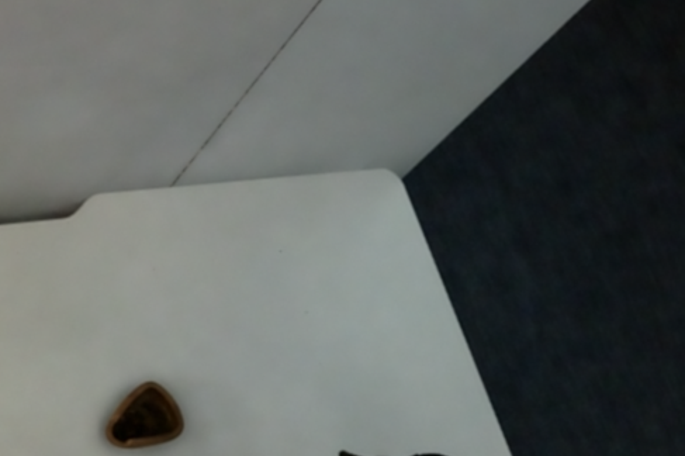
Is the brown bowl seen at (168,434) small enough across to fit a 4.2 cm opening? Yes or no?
No.
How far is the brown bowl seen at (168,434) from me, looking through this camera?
164 cm from the camera.
